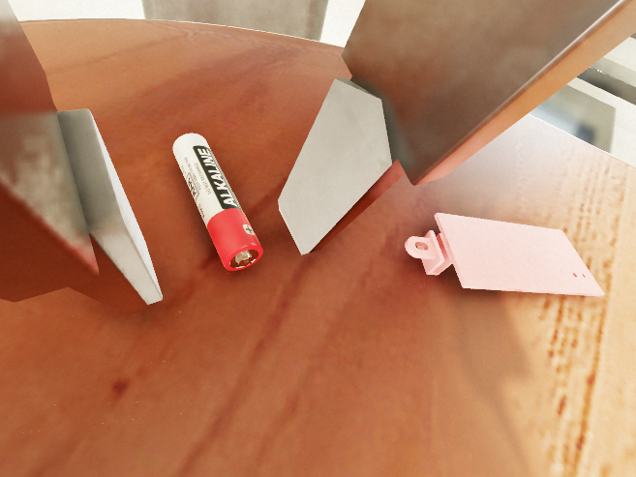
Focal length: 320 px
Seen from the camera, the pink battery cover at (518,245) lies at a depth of 4.1 inches.
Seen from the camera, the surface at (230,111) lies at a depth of 4.7 inches.
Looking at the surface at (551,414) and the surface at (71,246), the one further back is the surface at (551,414).
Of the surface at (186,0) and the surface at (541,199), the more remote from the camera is the surface at (186,0).
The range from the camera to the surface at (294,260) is 3.5 inches.
